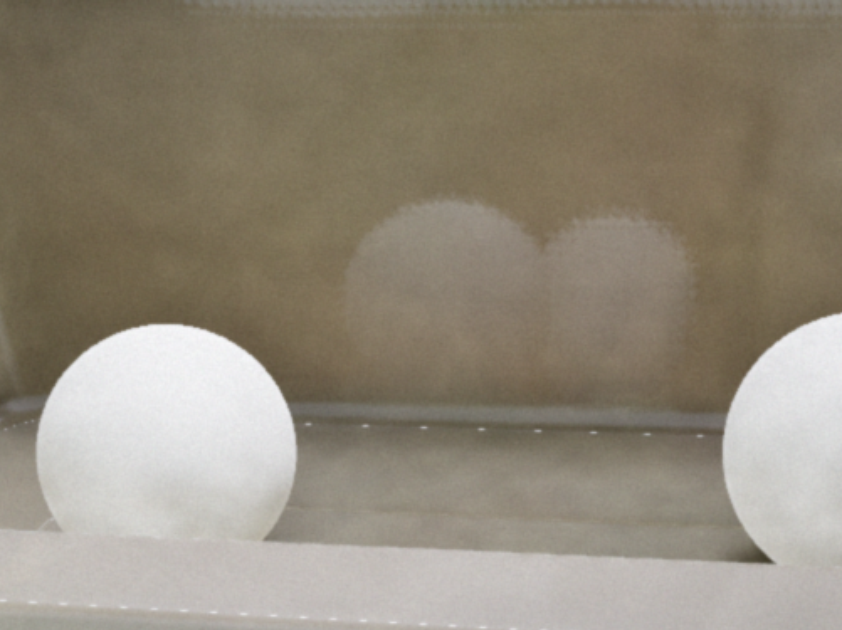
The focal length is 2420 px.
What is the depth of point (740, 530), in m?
0.372
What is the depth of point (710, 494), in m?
0.385
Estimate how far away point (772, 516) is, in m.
0.334
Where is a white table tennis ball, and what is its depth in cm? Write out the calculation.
Position in the image: (125, 469)
Edge pixels: (40, 425), (295, 436)
Size in the image = √((295 − 40)² + (436 − 425)²) = 255 px
True size ≈ 3.9 cm
Distance = focal length × true size ÷ size in the image = 2420 × 3.9 ÷ 255 = 37.0 cm
